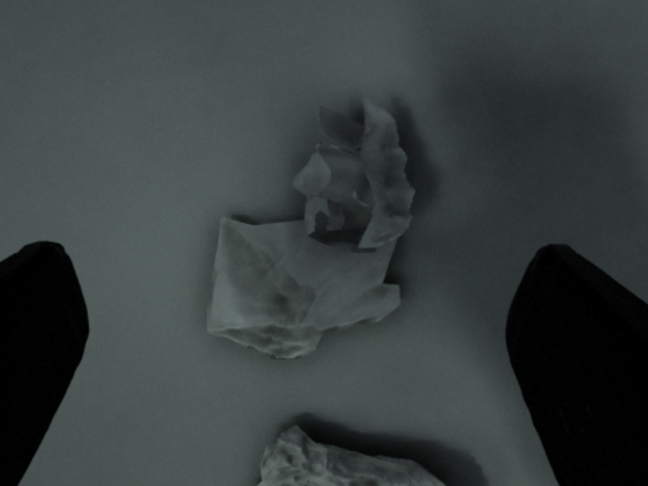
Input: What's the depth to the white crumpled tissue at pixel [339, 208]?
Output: 138 mm
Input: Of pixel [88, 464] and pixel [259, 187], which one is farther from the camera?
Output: Pixel [88, 464]
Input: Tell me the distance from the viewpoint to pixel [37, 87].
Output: 177 mm
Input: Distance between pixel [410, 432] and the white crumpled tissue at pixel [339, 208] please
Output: 116 mm
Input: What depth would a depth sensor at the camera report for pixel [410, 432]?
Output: 203 mm
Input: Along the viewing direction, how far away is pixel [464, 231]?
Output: 184 mm
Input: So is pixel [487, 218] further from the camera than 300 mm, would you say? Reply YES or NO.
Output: NO
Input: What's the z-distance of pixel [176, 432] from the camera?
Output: 206 mm
